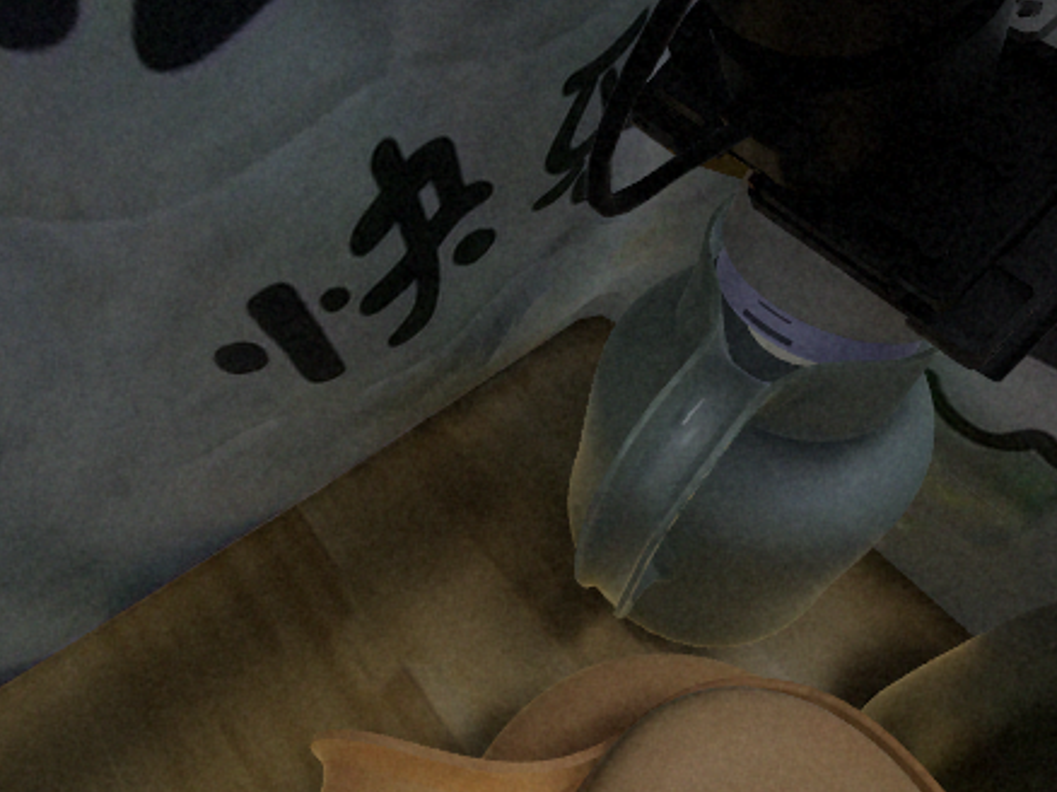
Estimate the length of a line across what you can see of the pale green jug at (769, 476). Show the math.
True size ≈ 13.8 cm
Edge pixels: (603, 350), (868, 552)
Size in the image = √((868 - 603)² + (552 - 350)²) = 333 px
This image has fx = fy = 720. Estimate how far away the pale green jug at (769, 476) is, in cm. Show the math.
Distance = focal length × true size / size in the image = 720 × 13.8 / 333 = 29.8 cm
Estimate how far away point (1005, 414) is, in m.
0.309
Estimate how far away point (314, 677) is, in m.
0.389
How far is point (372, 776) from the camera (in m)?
0.174
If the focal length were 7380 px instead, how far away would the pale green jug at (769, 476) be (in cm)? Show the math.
Distance = focal length × true size / size in the image = 7380 × 13.8 / 333 = 305.8 cm
